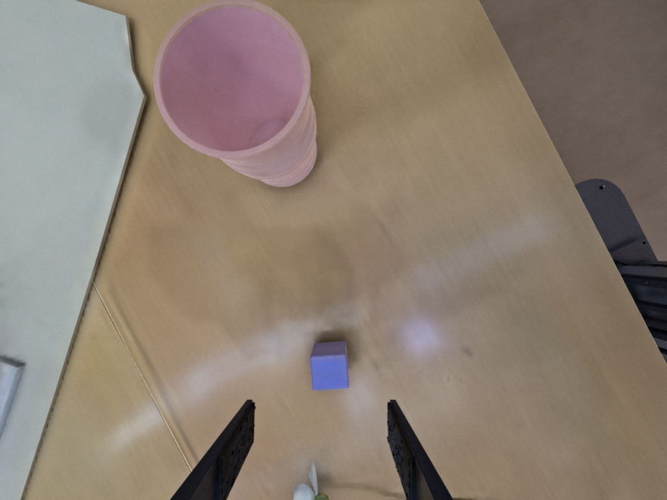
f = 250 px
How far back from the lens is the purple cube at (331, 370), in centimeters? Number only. 19.8
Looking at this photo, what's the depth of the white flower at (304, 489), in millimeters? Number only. 212
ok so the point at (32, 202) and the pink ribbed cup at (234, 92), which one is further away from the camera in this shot point at (32, 202)
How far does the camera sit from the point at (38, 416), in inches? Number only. 9.1
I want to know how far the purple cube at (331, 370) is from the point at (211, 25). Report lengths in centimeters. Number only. 23.4
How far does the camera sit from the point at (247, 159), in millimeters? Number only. 128
